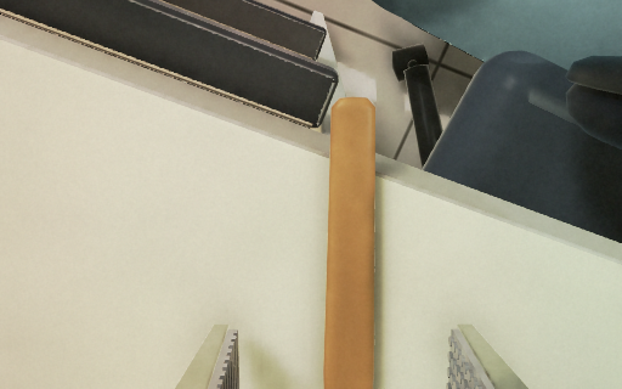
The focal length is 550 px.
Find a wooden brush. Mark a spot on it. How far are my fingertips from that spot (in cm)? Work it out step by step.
Where the fingertips would meet: pixel (342, 352), depth ~ 17.5 cm
Wooden brush: pixel (350, 297), depth ~ 17.2 cm
Forward = object depth - fingertip depth = 17.2 - 17.5 = -0.3 cm
Right of the fingertips ~ 0.2 cm
Down from the fingertips ~ -1.8 cm
Straight-line distance = sqrt(forward**2 + right**2 + down**2) = sqrt((-0.3)**2 + 0.2**2 + (-1.8)**2) = 1.8 cm
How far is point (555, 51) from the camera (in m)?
0.62
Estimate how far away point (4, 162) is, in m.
0.16
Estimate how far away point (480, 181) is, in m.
0.44
